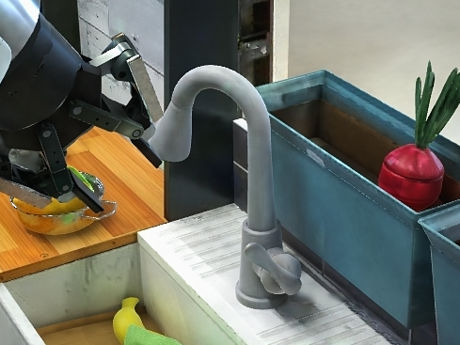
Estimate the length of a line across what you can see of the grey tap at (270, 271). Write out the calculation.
True size ≈ 3.3 cm
Opposite edges: (265, 289), (277, 253)
Apparent size = √((277 - 265)² + (289 - 253)²) = 38 px
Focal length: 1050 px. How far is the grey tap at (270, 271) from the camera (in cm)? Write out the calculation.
Depth = focal length × true size / apparent size = 1050 × 3.3 / 38 = 91.2 cm
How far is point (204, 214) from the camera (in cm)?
111.0
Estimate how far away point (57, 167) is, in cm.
73.3
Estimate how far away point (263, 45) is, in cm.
238.5
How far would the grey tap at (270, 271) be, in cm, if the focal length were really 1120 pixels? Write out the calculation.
Depth = focal length × true size / apparent size = 1120 × 3.3 / 38 = 97.3 cm
